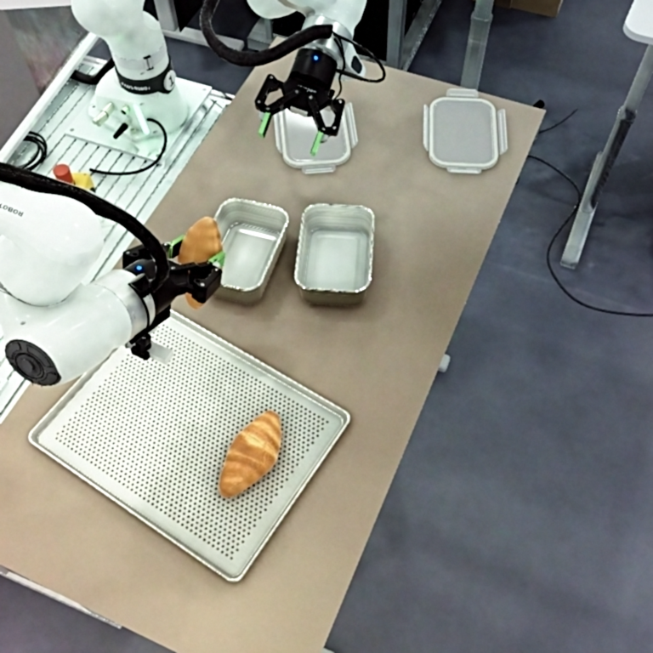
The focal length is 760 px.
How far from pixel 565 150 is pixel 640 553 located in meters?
1.427

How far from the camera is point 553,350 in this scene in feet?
7.436

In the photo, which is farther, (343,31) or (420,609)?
(420,609)

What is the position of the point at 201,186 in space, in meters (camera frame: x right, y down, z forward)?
(-0.240, -0.269, 1.453)

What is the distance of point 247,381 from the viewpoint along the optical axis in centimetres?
122.7

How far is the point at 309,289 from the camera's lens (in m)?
1.252

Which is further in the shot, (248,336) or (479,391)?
(479,391)

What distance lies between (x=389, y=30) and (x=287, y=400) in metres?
1.781

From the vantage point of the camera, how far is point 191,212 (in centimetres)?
141.9

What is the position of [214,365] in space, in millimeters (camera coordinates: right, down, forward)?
(-185, 64, 1246)

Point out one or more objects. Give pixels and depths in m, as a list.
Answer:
- silver metal container (344, 273): 1.338 m
- container lid (474, 144): 1.487 m
- silver perforated tray (263, 530): 1.099 m
- brown bread (250, 459): 1.111 m

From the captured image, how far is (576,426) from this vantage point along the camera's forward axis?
7.009 ft

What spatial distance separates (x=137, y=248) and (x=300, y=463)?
401mm

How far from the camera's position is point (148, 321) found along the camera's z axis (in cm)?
96.4

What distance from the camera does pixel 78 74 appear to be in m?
1.774

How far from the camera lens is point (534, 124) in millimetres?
1527

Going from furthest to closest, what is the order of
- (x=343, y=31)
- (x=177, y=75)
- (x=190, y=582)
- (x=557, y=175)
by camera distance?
(x=177, y=75), (x=557, y=175), (x=343, y=31), (x=190, y=582)

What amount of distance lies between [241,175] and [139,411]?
20.53 inches
